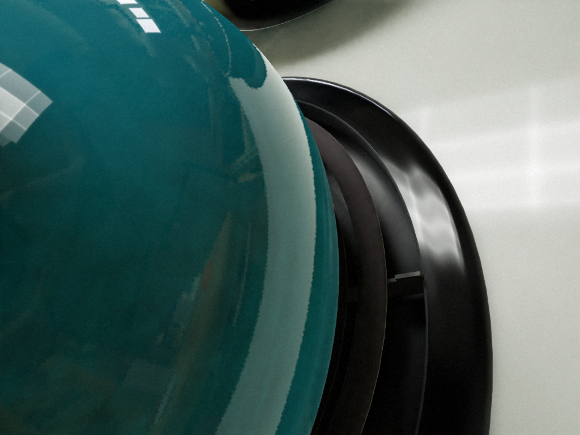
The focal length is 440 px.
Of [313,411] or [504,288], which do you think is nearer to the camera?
[313,411]

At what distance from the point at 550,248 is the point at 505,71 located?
61mm

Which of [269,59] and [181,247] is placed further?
[269,59]

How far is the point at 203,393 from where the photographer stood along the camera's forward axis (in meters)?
0.06

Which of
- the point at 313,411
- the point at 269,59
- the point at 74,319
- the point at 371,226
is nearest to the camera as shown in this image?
the point at 74,319

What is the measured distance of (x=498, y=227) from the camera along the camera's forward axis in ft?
0.39

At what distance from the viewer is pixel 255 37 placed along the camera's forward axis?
0.23m

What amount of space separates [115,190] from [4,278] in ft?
0.06

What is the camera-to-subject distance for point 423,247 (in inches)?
4.83

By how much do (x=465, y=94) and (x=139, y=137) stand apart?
115 millimetres

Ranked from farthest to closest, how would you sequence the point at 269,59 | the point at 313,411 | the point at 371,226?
1. the point at 269,59
2. the point at 371,226
3. the point at 313,411

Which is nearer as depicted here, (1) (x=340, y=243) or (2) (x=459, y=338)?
(2) (x=459, y=338)

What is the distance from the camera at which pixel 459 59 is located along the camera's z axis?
150 millimetres

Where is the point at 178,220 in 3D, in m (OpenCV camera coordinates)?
(-0.016, 0.000, 0.063)

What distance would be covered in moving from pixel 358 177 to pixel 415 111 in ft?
0.11

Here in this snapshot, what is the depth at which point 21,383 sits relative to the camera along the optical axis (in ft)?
0.17

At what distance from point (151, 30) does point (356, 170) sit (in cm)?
8.1

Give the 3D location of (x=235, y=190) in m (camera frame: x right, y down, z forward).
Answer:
(-0.009, -0.004, 0.071)

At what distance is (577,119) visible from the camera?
0.12 m

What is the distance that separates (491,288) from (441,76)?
77mm

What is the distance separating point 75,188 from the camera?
58 millimetres

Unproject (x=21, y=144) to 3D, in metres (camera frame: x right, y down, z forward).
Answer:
(-0.036, -0.010, 0.058)

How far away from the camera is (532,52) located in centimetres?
13.5
